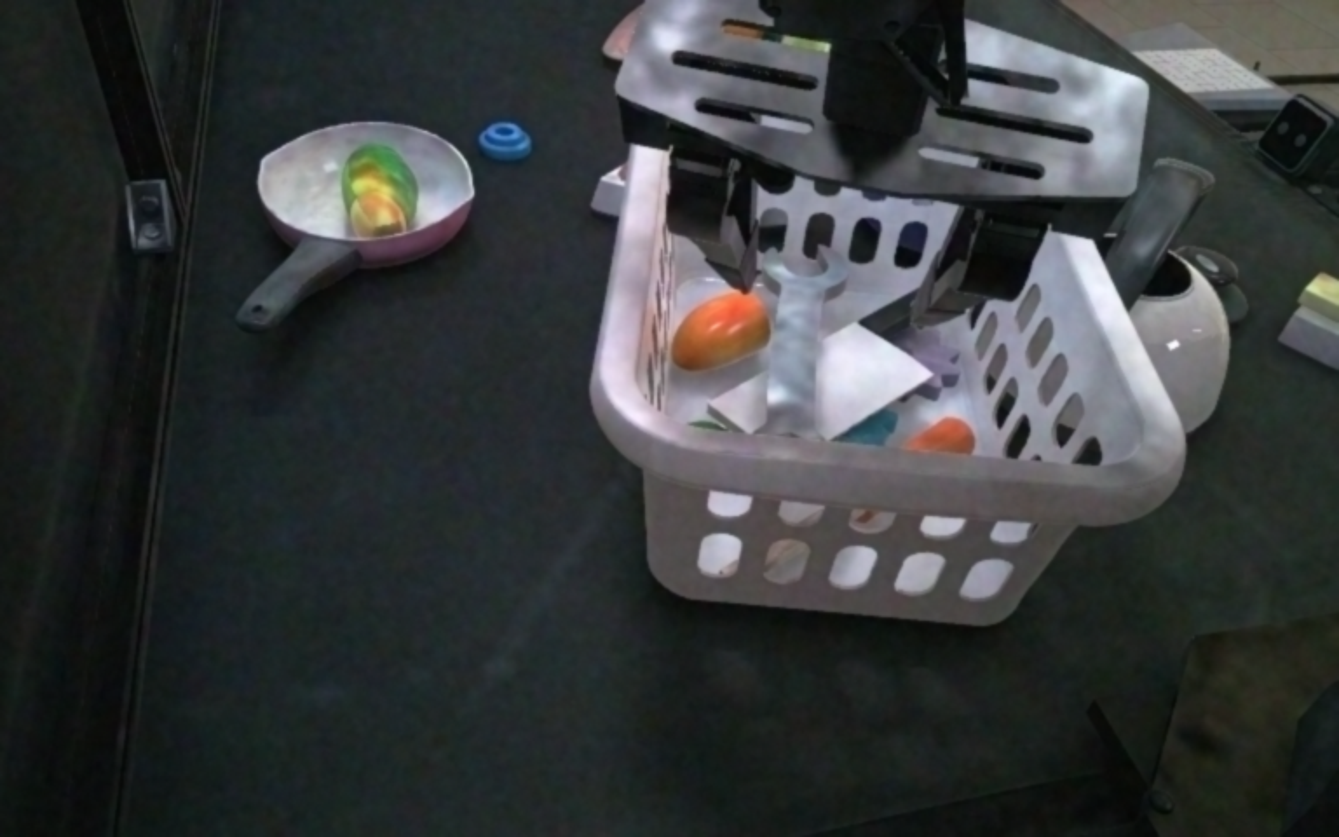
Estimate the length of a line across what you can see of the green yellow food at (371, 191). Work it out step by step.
Physical size ≈ 4.3 cm
Opposite edges: (343, 197), (416, 182)
Apparent size = √((416 − 343)² + (197 − 182)²) = 75 px
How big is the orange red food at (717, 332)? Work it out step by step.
Physical size ≈ 5.0 cm
Opposite edges: (671, 352), (765, 312)
Apparent size = √((765 − 671)² + (352 − 312)²) = 102 px
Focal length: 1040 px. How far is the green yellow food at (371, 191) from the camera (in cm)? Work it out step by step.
Distance = focal length × physical size ÷ apparent size = 1040 × 4.3 ÷ 75 = 59.6 cm
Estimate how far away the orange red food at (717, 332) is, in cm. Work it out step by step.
Distance = focal length × physical size ÷ apparent size = 1040 × 5.0 ÷ 102 = 51.0 cm
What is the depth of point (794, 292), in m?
0.52
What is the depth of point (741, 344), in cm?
50.7
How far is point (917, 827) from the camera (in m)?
0.36
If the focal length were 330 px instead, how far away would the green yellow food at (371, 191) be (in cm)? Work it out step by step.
Distance = focal length × physical size ÷ apparent size = 330 × 4.3 ÷ 75 = 18.9 cm
